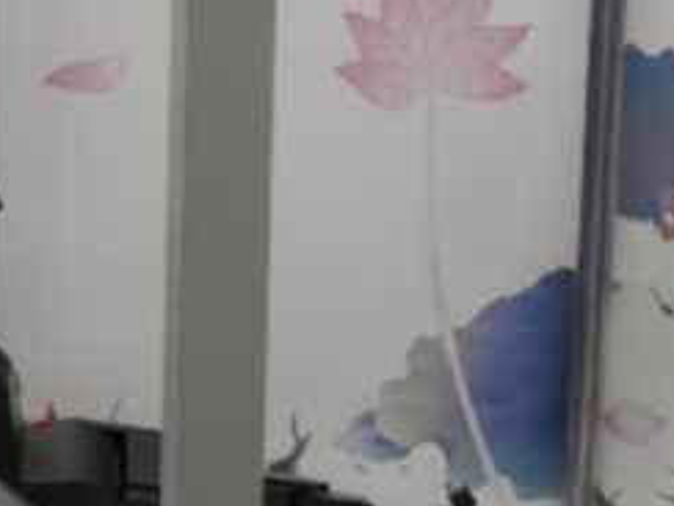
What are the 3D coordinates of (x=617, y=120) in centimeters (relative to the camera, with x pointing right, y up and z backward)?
(32.9, 15.6, -232.5)

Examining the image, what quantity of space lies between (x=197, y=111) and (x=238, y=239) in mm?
63

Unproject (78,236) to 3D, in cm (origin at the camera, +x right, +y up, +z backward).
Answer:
(-28.5, 1.8, -221.7)

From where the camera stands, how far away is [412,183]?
91.16 inches

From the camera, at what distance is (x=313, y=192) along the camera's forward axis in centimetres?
228.4

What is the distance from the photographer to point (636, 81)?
2290 millimetres

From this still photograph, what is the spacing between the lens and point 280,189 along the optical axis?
227.3 centimetres

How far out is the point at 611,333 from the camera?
7.681ft

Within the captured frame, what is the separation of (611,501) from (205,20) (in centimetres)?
151.6

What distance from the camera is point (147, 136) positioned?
7.306 ft

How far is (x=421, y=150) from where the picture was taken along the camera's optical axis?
231.4 cm

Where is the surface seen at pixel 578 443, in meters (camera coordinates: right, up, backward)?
(0.289, -0.228, -2.367)

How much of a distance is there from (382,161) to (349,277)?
0.458 feet

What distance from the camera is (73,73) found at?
2.20 meters

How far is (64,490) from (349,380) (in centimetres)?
39.4

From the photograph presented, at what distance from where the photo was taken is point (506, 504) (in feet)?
7.81

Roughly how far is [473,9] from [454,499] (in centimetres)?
56.9
